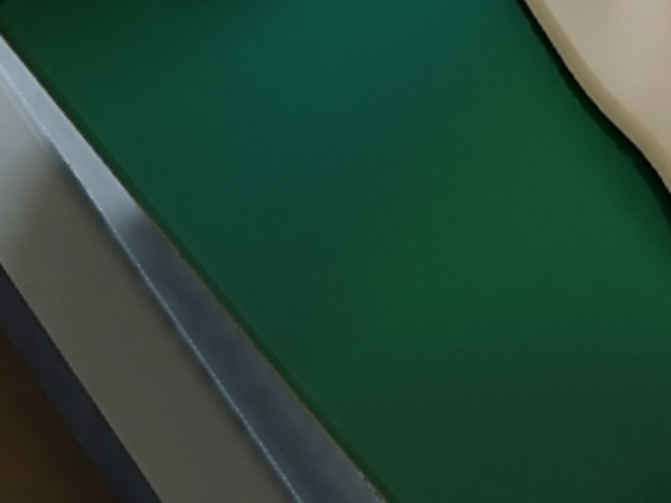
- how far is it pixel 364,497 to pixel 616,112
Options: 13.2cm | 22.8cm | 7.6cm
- 13.2cm
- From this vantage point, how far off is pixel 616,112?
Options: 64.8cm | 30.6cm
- 30.6cm
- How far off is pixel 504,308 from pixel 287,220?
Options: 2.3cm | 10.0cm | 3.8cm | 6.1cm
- 2.3cm
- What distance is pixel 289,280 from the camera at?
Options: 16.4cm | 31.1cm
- 31.1cm
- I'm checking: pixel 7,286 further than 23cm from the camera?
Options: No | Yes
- Yes
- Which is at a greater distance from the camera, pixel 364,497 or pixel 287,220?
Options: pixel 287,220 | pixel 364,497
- pixel 364,497
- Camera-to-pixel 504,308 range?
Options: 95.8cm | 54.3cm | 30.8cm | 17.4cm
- 30.8cm
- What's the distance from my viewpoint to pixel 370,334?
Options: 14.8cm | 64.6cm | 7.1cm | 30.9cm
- 30.9cm
